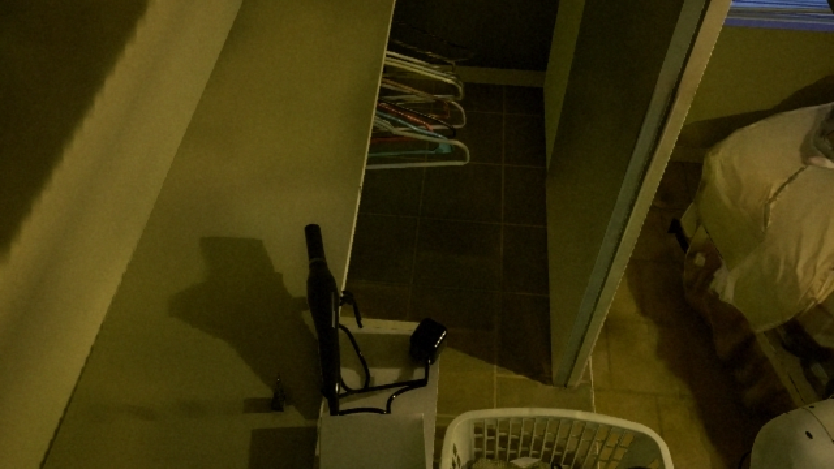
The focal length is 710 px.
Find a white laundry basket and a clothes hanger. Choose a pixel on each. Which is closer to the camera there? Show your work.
White laundry basket: pixel (643, 446), depth ≈ 189.9 cm
Clothes hanger: pixel (441, 147), depth ≈ 145.6 cm
Comparison: 145.6 < 189.9
Answer: clothes hanger
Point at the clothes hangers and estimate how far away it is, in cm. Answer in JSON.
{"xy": [375, 121], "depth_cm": 133.8}
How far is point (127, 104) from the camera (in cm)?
89.9
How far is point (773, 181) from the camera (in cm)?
247.6
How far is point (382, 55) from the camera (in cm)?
122.0
